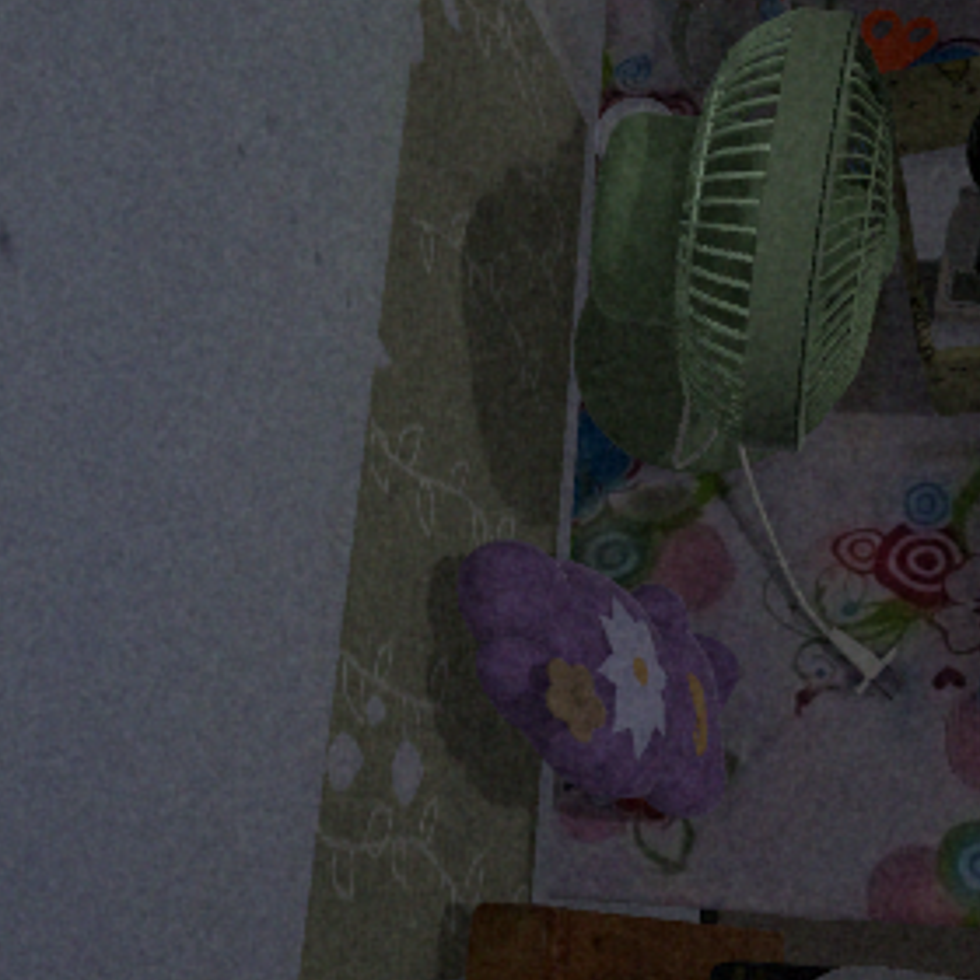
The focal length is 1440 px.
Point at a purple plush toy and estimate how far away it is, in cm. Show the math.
Pixel: (652, 705)
Endpoints: (561, 776), (621, 588)
Size in pixels = √((621 − 561)² + (776 − 588)²) = 197 px
True size ≈ 11.2 cm
Depth = focal length × true size / size in pixels = 1440 × 11.2 / 197 = 81.9 cm
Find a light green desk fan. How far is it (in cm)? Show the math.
Pixel: (726, 243)
Endpoints: (591, 217), (895, 260)
Size in pixels = √((895 − 591)² + (260 − 217)²) = 307 px
True size ≈ 15.4 cm
Depth = focal length × true size / size in pixels = 1440 × 15.4 / 307 = 72.2 cm
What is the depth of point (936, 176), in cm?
97.1
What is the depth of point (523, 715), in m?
0.72
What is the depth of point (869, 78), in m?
0.68
